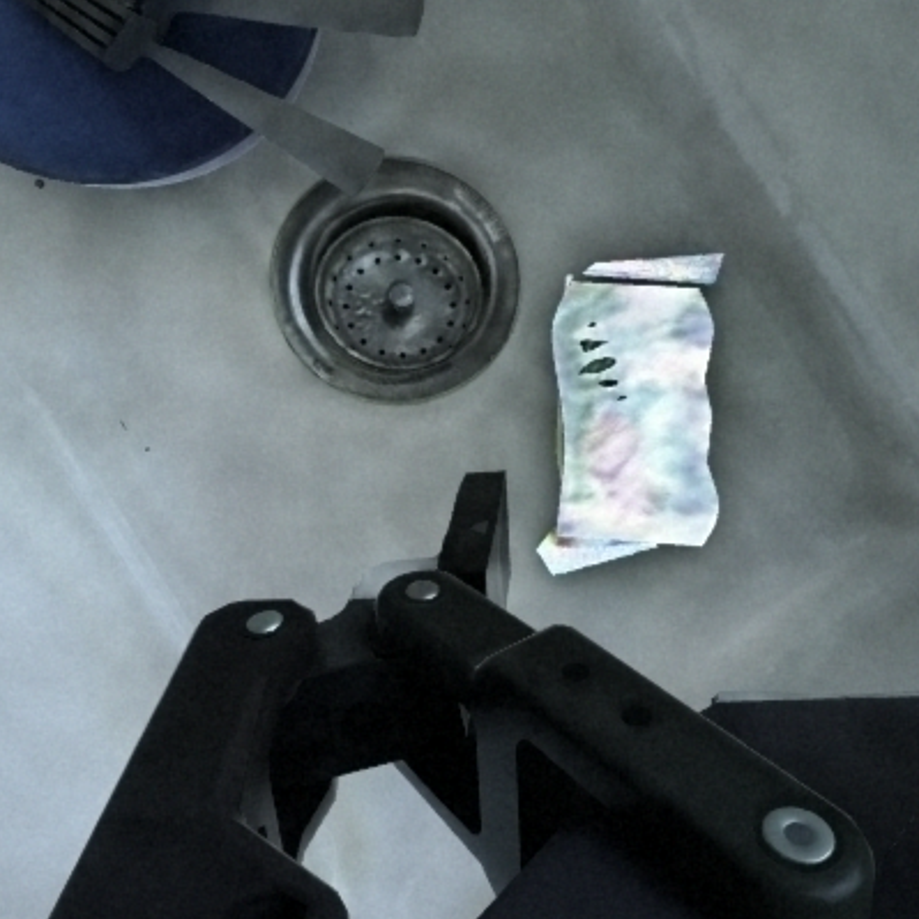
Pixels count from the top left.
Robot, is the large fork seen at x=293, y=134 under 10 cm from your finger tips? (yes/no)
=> No.
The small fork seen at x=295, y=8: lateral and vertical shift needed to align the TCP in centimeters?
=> Left 13.5 cm; up 10.3 cm.
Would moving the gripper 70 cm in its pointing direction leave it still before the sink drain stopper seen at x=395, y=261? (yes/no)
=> No.
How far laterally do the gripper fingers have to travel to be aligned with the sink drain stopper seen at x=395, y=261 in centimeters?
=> Left 12.0 cm.
